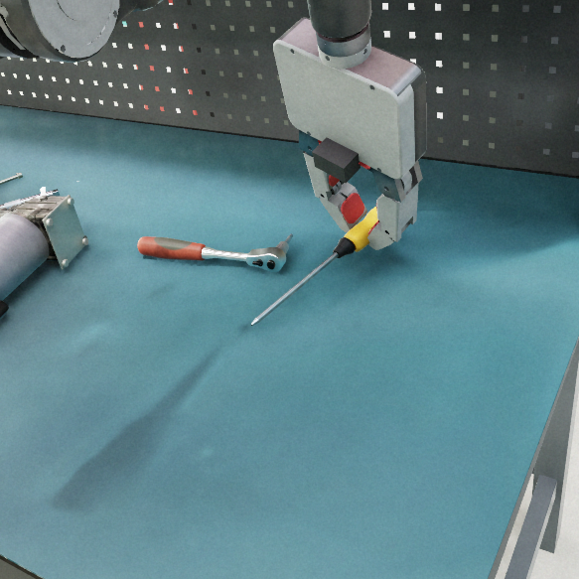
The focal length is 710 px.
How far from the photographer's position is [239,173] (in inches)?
42.95

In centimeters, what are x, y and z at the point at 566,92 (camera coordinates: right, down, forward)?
(35.0, -24.8, 89.1)

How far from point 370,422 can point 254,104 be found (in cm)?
67.7

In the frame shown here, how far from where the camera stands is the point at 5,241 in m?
0.861

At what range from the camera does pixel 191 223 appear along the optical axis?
982 millimetres

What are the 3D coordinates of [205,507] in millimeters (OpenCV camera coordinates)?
(-69, 179, 592)

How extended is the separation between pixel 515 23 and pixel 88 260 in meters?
0.621

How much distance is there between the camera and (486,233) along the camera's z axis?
866 mm

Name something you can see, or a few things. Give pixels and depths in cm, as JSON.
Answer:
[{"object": "yellow handled screwdriver", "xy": [360, 233], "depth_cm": 81.4}, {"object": "red handled ratchet wrench", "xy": [177, 246], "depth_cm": 89.2}]

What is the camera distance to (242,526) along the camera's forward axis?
572 mm

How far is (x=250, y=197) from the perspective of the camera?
1.023 m

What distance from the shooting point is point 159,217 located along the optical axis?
3.315 ft

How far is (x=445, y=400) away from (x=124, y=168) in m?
0.719

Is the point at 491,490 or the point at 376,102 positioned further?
the point at 376,102

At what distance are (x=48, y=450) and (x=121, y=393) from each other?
0.087 metres

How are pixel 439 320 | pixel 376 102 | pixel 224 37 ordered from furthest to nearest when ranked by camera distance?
pixel 224 37 > pixel 439 320 > pixel 376 102

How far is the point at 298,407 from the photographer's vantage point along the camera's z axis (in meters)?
0.671

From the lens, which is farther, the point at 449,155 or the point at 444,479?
the point at 449,155
